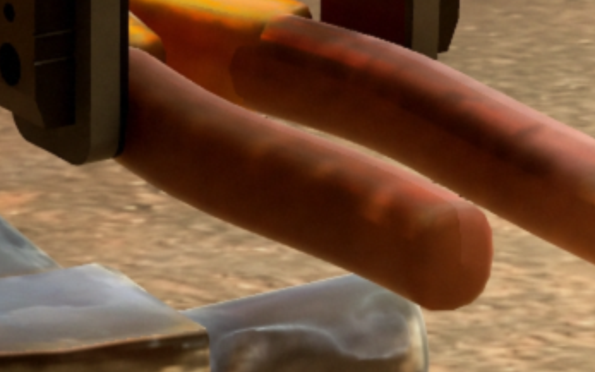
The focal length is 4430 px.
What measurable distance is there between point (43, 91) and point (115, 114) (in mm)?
11

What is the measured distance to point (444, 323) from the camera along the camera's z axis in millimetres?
858

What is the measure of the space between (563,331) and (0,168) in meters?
0.154

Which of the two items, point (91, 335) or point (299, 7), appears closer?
point (299, 7)

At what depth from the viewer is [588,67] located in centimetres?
102.1

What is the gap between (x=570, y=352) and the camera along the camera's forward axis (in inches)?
33.15

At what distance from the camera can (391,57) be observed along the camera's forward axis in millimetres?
666

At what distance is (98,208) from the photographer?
3.034ft

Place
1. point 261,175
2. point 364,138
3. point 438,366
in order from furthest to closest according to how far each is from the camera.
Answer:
point 438,366, point 364,138, point 261,175

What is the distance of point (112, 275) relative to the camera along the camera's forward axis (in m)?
0.801

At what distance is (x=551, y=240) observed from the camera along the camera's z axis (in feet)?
2.063

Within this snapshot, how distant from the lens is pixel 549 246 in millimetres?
901

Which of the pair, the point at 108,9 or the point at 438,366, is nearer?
the point at 108,9

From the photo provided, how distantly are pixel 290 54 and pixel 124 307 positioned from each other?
0.119m

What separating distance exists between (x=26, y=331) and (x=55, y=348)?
0.033 feet

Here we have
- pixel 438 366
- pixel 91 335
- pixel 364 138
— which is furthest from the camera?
pixel 438 366

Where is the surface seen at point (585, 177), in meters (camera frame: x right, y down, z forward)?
(0.040, -0.001, 0.620)

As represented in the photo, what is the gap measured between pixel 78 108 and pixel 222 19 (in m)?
0.042

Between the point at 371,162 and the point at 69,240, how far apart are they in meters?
0.291

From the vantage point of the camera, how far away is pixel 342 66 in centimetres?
66.9

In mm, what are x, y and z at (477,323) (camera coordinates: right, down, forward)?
(35, 27, 858)

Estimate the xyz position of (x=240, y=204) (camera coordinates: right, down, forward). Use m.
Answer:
(-0.008, 0.003, 0.630)

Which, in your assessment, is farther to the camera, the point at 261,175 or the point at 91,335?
the point at 91,335
